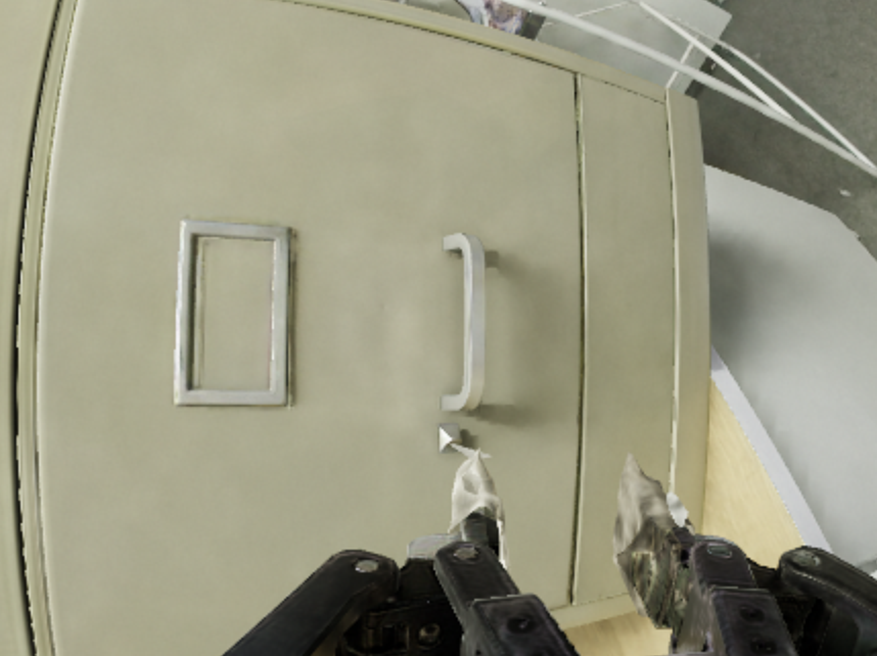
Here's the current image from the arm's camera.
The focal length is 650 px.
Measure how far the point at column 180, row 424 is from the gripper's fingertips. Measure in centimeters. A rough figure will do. About 19 cm from the point at column 180, row 424.
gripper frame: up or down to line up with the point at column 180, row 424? Move the gripper down.
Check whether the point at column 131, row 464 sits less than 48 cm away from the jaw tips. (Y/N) Y
